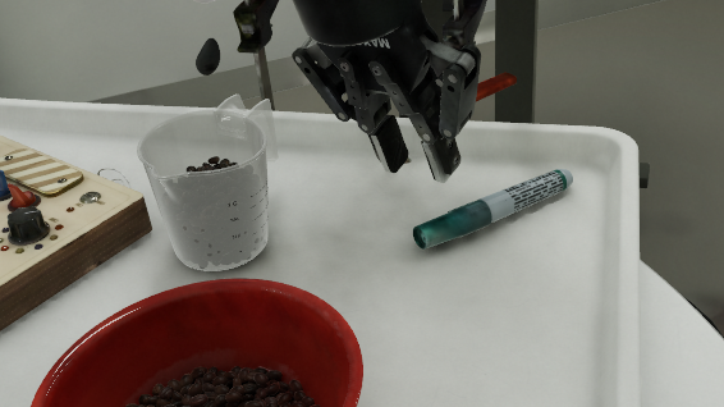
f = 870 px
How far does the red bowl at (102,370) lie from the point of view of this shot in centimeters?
47.2cm
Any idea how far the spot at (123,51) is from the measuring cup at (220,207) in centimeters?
185.8cm
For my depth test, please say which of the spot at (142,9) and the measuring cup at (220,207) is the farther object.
the spot at (142,9)
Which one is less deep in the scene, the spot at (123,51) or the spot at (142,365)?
the spot at (142,365)
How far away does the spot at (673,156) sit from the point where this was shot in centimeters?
206.0cm
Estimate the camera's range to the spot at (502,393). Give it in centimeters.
48.5cm
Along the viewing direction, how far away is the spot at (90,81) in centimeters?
230.5cm
